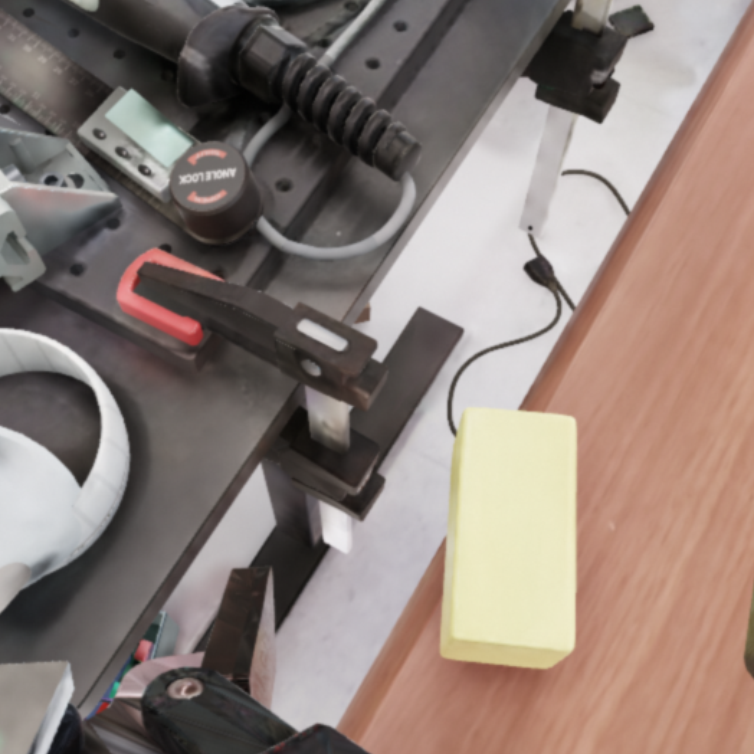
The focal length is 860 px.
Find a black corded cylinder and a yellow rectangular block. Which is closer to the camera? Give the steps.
Black corded cylinder: pixel (173, 23), depth ≈ 35.3 cm
Yellow rectangular block: pixel (504, 577), depth ≈ 20.3 cm
Comparison: 20.3 < 35.3
Answer: yellow rectangular block
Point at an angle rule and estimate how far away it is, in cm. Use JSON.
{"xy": [131, 157], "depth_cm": 34.4}
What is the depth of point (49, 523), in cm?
28.3
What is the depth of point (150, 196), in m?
0.350
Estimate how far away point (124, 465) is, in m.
0.312
